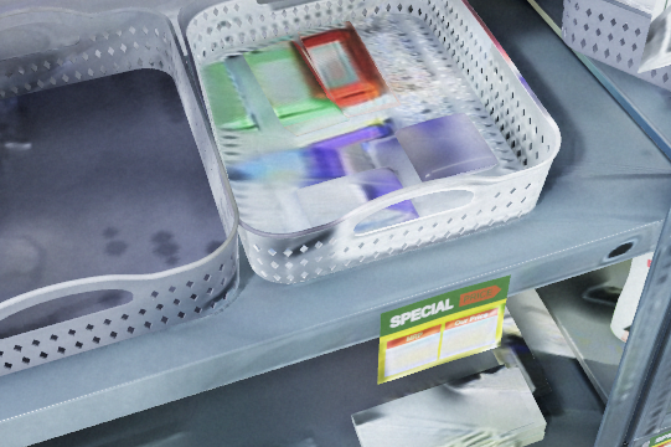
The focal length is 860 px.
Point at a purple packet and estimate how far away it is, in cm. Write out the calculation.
Location: (444, 150)
Edge pixels: (408, 157), (483, 138)
Span in the image = sqrt((483 - 408)^2 + (157 - 138)^2) = 77 px
Real span ≈ 6.7 cm
Distance = focal length * real span / span in the image = 860 * 6.7 / 77 = 74.8 cm
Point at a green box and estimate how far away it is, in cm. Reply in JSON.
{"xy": [299, 91], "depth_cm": 80.8}
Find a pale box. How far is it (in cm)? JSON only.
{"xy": [422, 428], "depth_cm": 95.2}
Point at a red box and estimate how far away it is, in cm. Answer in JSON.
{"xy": [357, 72], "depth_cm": 83.5}
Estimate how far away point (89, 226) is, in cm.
70.6
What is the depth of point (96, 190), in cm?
73.6
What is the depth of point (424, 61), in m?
0.852
